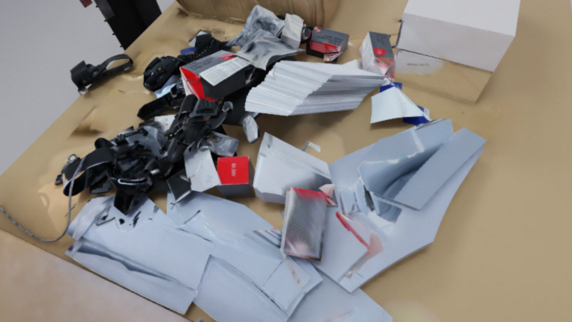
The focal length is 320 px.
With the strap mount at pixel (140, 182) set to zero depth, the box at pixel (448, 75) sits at 9 cm.
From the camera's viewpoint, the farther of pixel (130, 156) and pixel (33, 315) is pixel (130, 156).
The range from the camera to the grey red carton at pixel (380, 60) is 68 cm.
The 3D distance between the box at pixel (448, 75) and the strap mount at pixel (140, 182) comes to 63 cm.
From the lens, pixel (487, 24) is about 54 cm away.
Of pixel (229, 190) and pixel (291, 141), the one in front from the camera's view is pixel (229, 190).
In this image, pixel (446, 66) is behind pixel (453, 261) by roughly 14 cm.
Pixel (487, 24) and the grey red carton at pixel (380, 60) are 20 cm apart.
